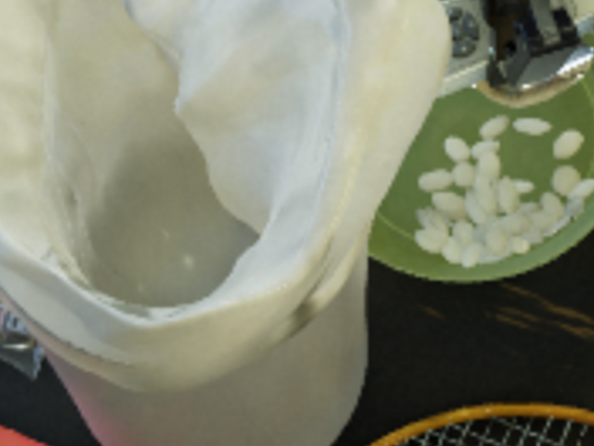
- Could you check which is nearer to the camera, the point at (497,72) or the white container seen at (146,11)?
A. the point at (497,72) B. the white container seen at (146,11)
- B
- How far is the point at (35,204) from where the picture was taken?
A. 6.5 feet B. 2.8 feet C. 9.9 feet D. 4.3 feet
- D
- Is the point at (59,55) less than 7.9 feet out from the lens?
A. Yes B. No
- A
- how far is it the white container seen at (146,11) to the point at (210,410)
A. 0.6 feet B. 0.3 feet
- A
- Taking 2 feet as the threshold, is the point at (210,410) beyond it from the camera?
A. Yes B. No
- A
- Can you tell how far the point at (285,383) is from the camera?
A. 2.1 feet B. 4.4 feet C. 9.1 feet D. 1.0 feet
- B
